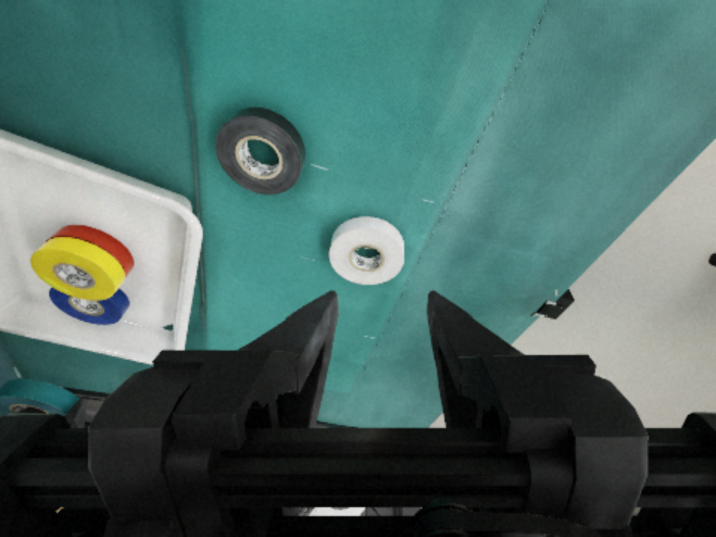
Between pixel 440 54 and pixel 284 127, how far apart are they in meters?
0.128

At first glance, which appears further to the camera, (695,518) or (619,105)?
(619,105)

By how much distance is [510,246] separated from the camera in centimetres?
37.9

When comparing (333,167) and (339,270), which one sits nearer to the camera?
(333,167)

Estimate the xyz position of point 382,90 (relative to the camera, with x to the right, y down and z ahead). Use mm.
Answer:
(21, -136, 266)

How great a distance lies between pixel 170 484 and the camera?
0.220 ft

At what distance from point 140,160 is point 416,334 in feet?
1.239

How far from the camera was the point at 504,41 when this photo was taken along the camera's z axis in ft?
0.771

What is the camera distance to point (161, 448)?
6.5 centimetres

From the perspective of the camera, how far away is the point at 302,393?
12.1 cm

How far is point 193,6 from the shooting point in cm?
24.6

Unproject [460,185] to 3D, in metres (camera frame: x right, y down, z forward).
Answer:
(0.102, -0.081, 0.333)

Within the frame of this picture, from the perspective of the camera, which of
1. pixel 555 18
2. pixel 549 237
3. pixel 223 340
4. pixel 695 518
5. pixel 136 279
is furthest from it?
pixel 223 340

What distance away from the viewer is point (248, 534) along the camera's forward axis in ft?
0.254

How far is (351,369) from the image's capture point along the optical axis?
541mm

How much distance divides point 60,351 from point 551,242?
71.0 centimetres

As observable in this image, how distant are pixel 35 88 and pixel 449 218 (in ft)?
1.202
